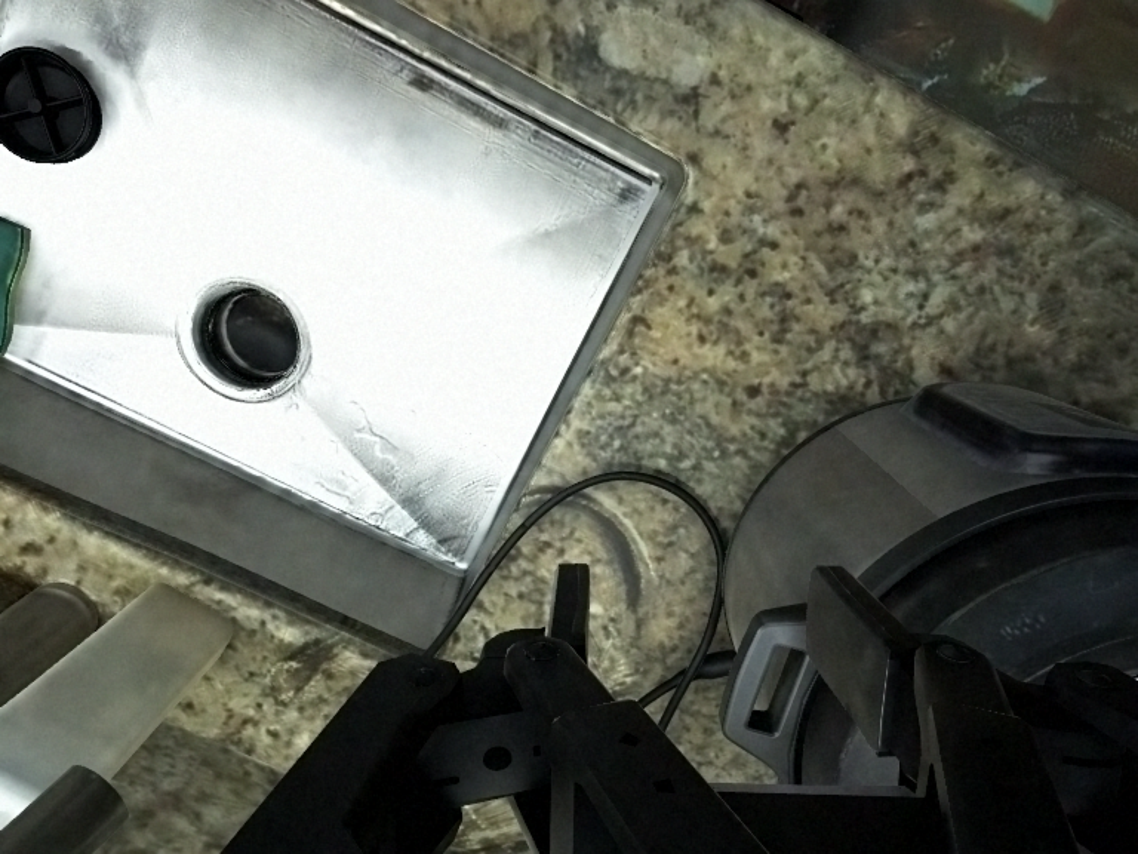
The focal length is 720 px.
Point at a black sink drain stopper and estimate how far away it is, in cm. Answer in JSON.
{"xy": [43, 94], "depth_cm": 55.2}
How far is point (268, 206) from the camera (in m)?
0.584
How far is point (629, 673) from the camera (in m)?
0.513
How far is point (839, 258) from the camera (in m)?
0.429
